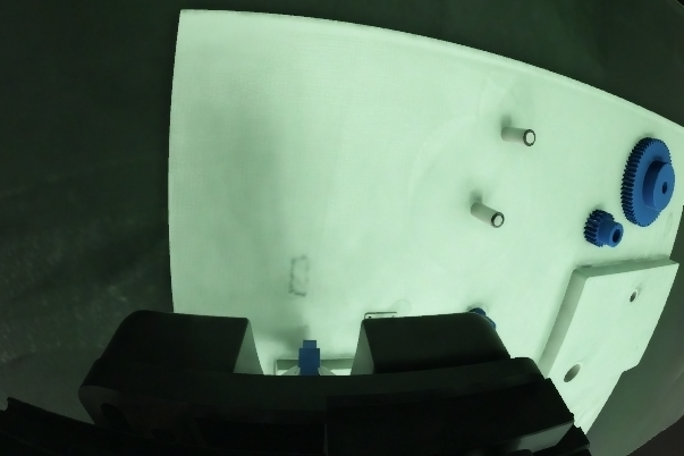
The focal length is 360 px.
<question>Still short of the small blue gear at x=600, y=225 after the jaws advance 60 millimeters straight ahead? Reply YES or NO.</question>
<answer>NO.</answer>
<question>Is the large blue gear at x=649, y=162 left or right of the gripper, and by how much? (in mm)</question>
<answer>225 millimeters right.</answer>
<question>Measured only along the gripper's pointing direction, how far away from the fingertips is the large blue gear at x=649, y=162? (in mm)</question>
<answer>55 millimeters.</answer>
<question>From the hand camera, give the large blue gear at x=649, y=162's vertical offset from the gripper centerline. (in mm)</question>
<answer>83 millimeters up.</answer>
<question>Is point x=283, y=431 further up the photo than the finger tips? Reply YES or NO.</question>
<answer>NO.</answer>
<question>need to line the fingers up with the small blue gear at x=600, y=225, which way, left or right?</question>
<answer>Right.</answer>
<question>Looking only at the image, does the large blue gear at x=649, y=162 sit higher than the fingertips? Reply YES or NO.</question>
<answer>YES.</answer>
